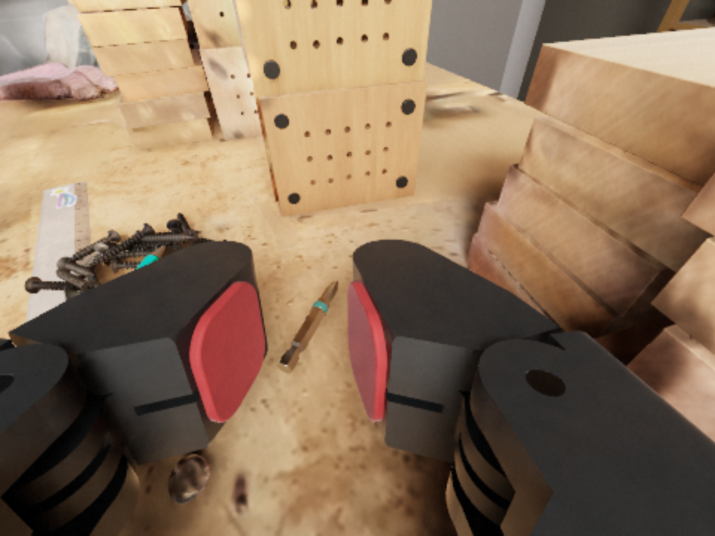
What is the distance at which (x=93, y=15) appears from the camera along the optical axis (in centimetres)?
22.2

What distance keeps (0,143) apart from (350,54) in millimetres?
364

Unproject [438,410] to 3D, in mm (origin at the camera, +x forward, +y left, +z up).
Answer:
(77, -18, -33)

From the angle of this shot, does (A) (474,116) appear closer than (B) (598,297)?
No

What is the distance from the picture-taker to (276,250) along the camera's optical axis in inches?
7.07

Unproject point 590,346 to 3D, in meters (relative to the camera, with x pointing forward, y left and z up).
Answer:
(0.064, -0.044, -0.015)

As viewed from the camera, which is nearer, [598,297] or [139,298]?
[139,298]

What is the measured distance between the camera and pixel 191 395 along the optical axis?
3.11 inches

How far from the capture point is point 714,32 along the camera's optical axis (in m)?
0.117

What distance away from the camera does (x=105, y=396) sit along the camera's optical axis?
0.068 m

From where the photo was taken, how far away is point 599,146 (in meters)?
0.095

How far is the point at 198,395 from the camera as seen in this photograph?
7.9 cm

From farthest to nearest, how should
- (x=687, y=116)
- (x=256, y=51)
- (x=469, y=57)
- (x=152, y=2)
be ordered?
(x=469, y=57)
(x=152, y=2)
(x=256, y=51)
(x=687, y=116)

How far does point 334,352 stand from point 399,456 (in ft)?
0.145

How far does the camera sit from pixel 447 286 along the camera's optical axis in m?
0.085

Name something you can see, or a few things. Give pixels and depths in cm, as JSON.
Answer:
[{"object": "wooden block", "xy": [145, 60], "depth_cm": 24.7}]

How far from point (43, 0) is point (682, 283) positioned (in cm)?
94.3

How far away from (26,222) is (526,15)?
113.1 centimetres
